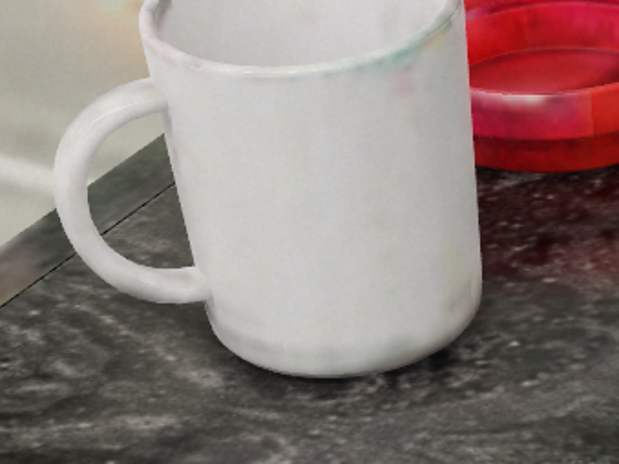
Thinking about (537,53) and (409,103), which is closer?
(409,103)

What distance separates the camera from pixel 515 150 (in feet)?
2.678

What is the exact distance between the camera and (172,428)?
731mm

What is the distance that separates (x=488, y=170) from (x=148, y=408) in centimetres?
14.1

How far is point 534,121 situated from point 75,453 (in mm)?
166

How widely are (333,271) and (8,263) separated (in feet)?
0.420

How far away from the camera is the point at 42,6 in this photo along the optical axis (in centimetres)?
107.8

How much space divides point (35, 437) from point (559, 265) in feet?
0.488

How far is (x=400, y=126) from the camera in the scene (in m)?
0.704

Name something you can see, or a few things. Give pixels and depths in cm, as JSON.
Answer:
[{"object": "white mug", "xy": [313, 125], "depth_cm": 69.7}]

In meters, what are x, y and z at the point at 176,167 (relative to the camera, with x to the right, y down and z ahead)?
(-0.033, -0.016, 0.732)

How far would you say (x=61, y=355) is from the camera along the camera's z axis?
2.516 feet

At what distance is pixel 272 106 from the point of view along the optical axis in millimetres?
695

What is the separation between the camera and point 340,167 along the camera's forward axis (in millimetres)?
704

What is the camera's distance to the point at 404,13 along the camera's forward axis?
2.464ft

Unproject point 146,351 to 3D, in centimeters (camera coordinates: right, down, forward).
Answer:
(-4.2, 3.1, 76.4)
